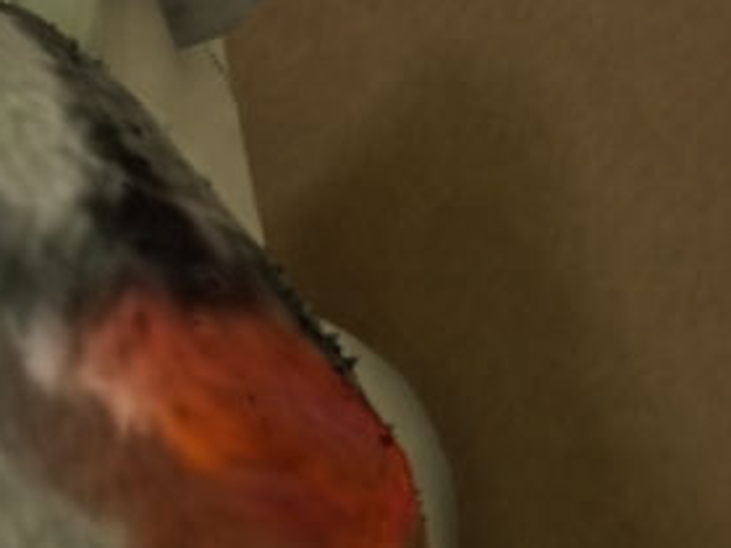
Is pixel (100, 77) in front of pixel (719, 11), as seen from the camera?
yes
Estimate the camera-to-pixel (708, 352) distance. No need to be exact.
14 in
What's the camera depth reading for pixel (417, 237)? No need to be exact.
16 in
